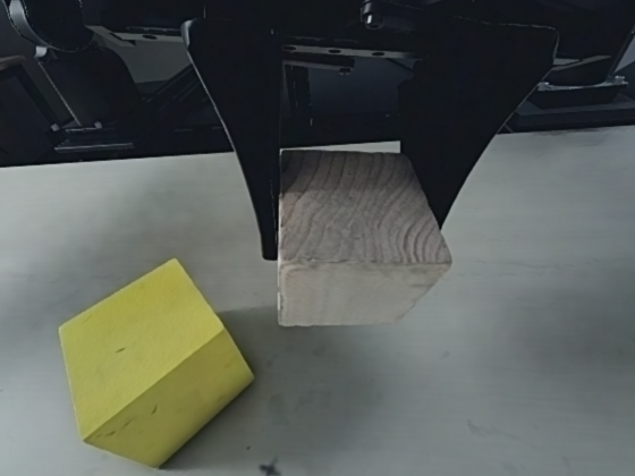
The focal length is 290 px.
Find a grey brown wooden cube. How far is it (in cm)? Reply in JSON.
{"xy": [344, 272], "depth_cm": 8.1}
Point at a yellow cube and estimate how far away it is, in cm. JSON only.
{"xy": [121, 360], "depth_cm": 12.1}
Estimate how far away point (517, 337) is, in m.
0.17
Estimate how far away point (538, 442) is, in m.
0.13
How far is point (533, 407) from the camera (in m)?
0.14
